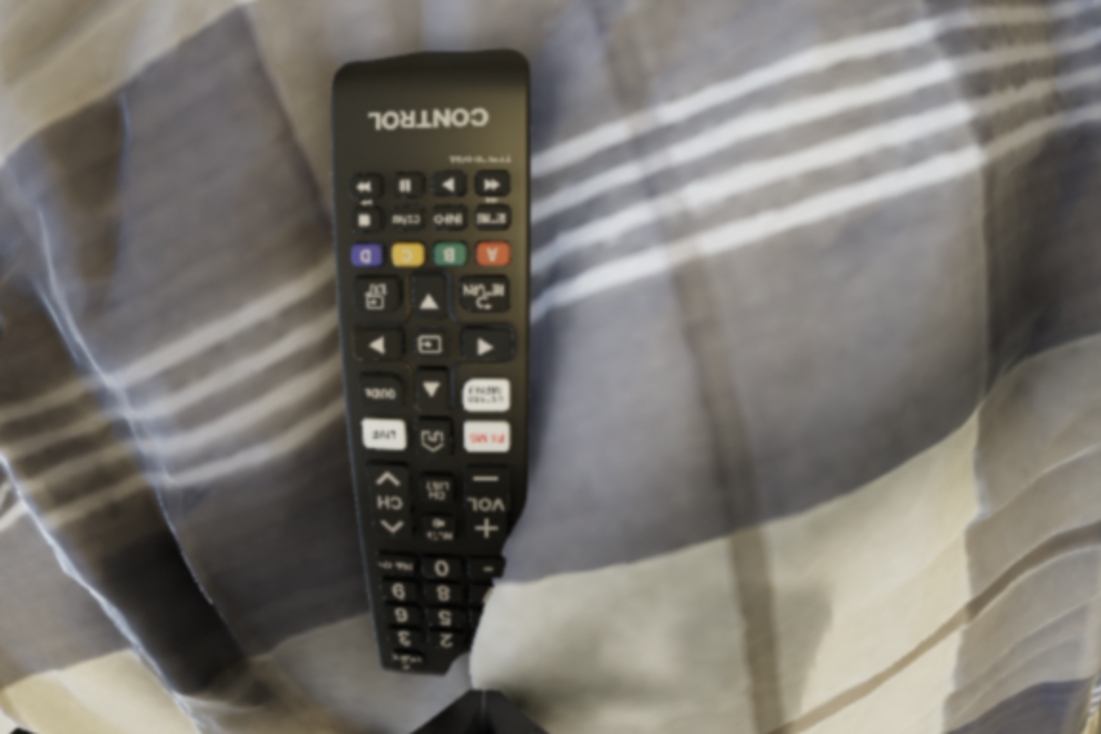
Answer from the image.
From the lens, the black remote is about 13.6 cm away.
For the black remote, the width is 4.2 cm.
